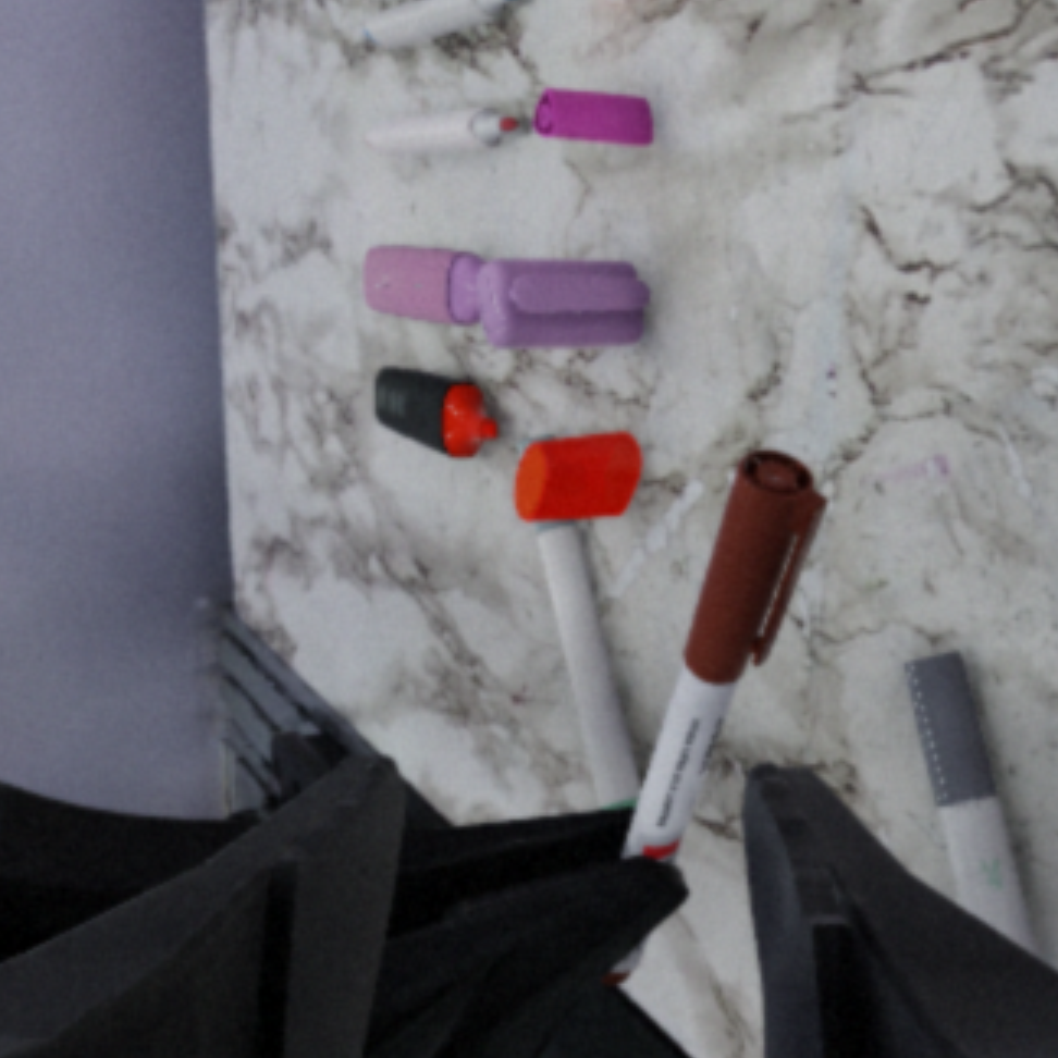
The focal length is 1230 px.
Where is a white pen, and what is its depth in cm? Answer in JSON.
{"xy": [484, 125], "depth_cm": 39.5}
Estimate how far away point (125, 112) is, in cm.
70.1
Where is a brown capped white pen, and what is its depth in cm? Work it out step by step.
Position in the image: (765, 511)
Edge pixels: (712, 556), (796, 584)
Apparent span = sqrt((796 - 712)**2 + (584 - 556)**2) = 89 px
True span ~ 1.3 cm
Depth = focal length * true span / apparent span = 1230 * 1.3 / 89 = 18.0 cm
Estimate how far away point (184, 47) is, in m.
0.71
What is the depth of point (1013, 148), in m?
0.24
